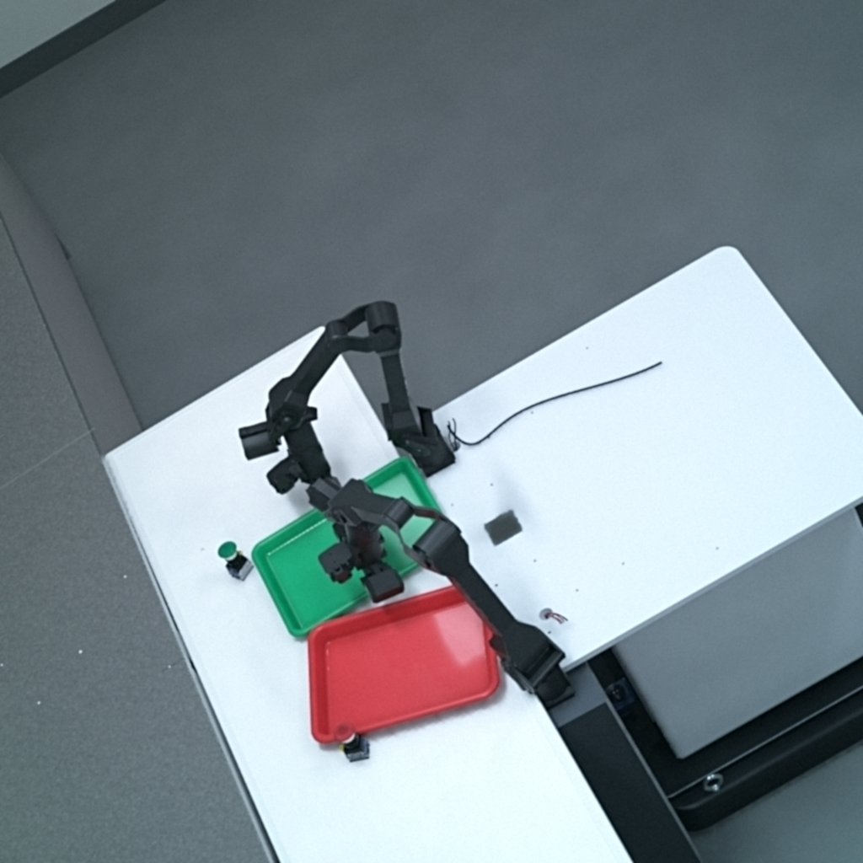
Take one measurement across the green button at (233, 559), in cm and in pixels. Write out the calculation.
True size: about 8.1 cm
Endpoints: (220, 544), (247, 576)
Size in pixels = sqrt((247 - 220)^2 + (576 - 544)^2) = 42 px
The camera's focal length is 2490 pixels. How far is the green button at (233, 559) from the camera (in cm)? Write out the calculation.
Depth = focal length * true size / size in pixels = 2490 * 8.1 / 42 = 480.2 cm
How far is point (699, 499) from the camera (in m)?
4.32
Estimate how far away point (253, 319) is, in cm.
615.4
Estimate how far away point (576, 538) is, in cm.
436.8
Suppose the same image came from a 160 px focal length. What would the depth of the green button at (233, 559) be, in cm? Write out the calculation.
Depth = focal length * true size / size in pixels = 160 * 8.1 / 42 = 30.9 cm
